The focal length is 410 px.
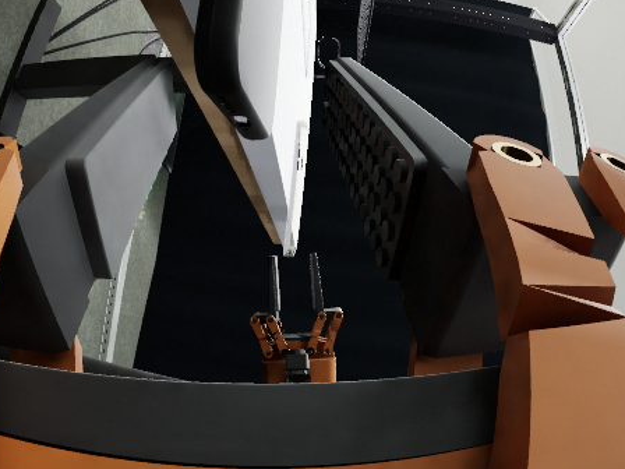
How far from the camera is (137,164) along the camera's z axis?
0.220 feet

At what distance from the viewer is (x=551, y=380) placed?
0.056ft

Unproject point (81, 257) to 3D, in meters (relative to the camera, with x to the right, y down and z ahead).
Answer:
(-0.032, 0.003, 0.049)

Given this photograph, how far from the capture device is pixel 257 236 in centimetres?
175.7

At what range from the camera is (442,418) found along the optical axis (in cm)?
2.1

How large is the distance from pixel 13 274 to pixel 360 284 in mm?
1700

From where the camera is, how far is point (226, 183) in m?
1.80

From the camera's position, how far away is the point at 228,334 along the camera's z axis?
1.65m

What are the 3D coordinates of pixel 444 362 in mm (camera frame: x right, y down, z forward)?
(18, 17, 51)

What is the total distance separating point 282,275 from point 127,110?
5.540 ft

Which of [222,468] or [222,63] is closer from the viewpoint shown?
[222,468]

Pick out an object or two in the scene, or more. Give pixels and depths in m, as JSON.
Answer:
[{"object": "clear plastic tray", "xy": [338, 30], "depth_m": 0.410}]

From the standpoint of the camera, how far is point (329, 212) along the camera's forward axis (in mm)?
1769

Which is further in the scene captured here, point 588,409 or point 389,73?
point 389,73

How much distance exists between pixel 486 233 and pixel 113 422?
0.03 m

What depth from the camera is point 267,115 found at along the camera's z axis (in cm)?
13.8

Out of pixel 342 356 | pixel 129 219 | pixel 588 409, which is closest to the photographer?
pixel 588 409

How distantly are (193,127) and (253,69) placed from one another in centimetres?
184.8
